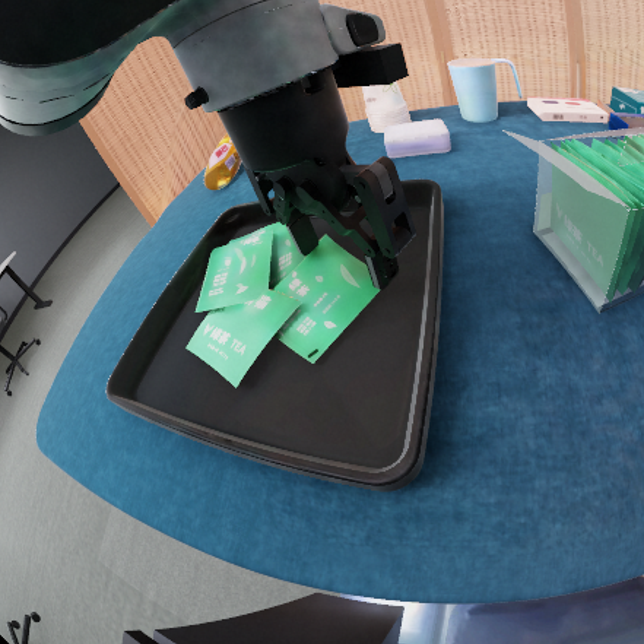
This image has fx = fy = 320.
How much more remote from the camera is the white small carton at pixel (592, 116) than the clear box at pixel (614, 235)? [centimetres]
18.1 cm, approximately.
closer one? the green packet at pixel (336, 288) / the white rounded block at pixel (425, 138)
Pretty sure it's the green packet.
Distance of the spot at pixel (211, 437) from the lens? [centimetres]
Depth: 19.5 cm.
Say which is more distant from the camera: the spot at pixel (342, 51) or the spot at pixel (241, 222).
The spot at pixel (241, 222), it's more distant.
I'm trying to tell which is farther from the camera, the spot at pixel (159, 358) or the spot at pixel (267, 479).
I think the spot at pixel (159, 358).
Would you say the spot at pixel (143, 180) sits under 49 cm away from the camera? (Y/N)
N.
